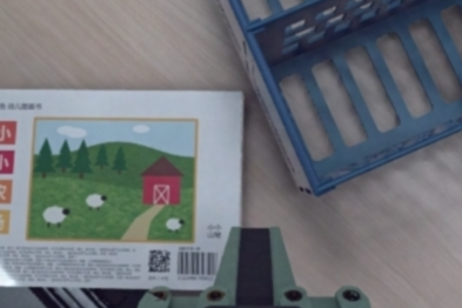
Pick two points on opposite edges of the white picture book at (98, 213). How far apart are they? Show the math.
Physical size ≈ 12.5 cm
Endpoints: (97, 287), (101, 90)
Size in pixels = √((101 - 97)² + (287 - 90)²) = 197 px
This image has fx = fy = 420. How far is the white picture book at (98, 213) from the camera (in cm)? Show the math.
Depth = focal length · physical size / size in pixels = 420 · 12.5 / 197 = 26.6 cm
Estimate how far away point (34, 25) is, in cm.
29.2
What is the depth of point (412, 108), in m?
0.282
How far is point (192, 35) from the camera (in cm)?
29.0
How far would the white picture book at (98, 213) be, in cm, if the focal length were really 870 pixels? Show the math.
Depth = focal length · physical size / size in pixels = 870 · 12.5 / 197 = 55.2 cm
